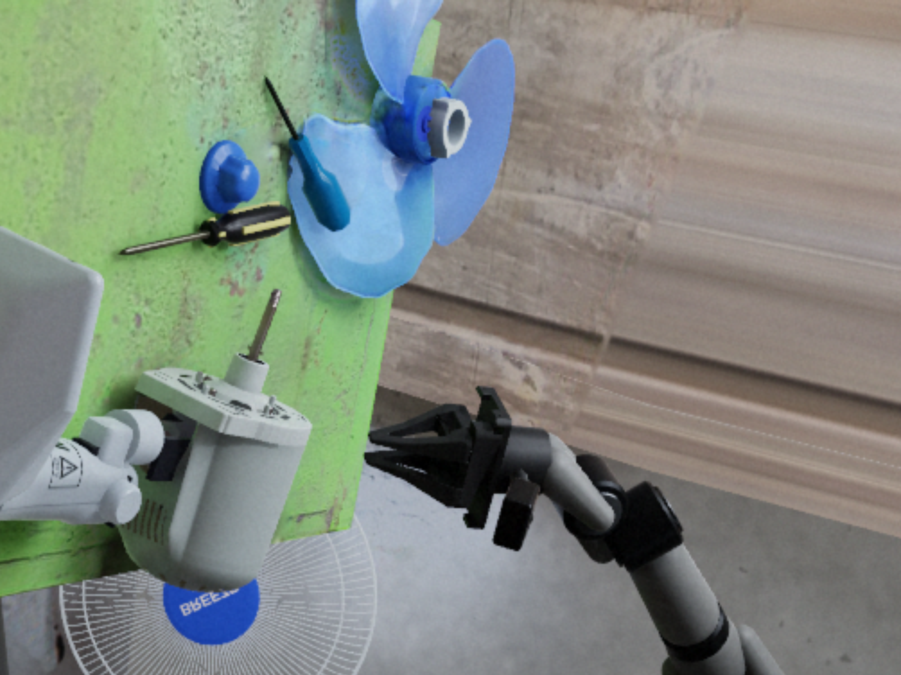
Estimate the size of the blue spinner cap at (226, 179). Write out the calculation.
True span ≈ 4.5 cm
Edge pixels: (211, 147), (238, 202)
Apparent span = √((238 - 211)² + (202 - 147)²) = 61 px
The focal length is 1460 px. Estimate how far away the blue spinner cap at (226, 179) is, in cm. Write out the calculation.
Distance = focal length · true span / apparent span = 1460 · 4.5 / 61 = 107.7 cm
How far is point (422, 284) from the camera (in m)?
1.834
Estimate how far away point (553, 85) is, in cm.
169.9
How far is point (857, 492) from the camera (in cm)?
163.5
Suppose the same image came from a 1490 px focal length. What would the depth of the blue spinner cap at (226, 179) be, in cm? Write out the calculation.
Distance = focal length · true span / apparent span = 1490 · 4.5 / 61 = 109.9 cm
